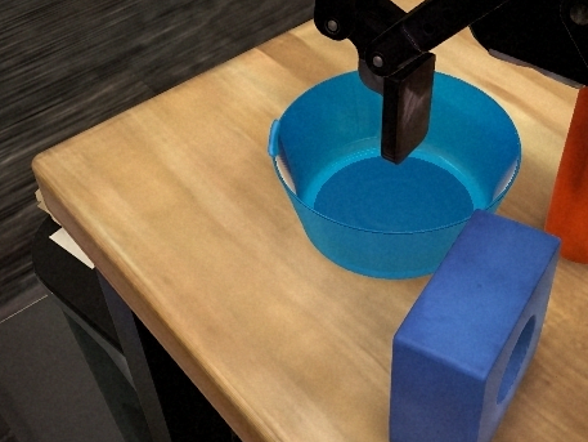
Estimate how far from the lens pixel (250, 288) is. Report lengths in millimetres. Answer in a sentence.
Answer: The depth of pixel (250, 288) is 440 millimeters.
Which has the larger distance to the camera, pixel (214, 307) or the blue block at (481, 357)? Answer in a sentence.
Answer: When pixel (214, 307) and the blue block at (481, 357) are compared by camera distance, the farther is pixel (214, 307).
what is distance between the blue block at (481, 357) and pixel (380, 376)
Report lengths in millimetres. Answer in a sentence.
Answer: The vector from the blue block at (481, 357) to pixel (380, 376) has a length of 95 millimeters.
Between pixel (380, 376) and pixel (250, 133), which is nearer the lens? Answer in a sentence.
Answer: For pixel (250, 133) versus pixel (380, 376), closer to the camera is pixel (380, 376).
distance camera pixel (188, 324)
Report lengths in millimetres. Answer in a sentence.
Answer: Relative to the camera, pixel (188, 324) sits at a depth of 427 millimeters.
